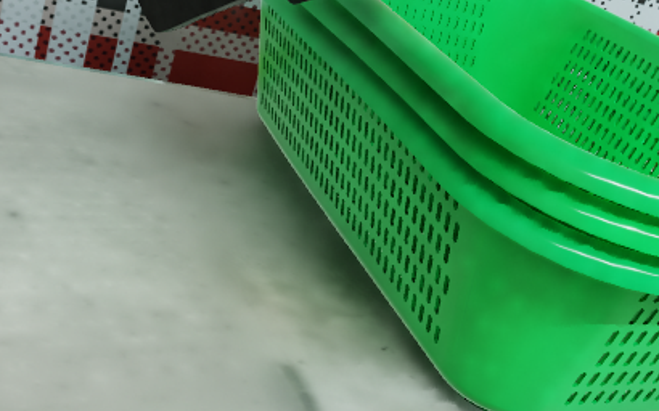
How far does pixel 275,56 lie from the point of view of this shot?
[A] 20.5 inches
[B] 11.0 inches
A
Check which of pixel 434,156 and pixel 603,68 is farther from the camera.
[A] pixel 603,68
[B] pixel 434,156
A
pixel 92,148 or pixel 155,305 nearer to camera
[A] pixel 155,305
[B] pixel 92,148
A
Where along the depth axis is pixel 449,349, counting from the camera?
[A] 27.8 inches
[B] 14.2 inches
B
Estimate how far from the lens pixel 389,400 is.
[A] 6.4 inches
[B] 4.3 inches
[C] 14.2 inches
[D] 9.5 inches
C
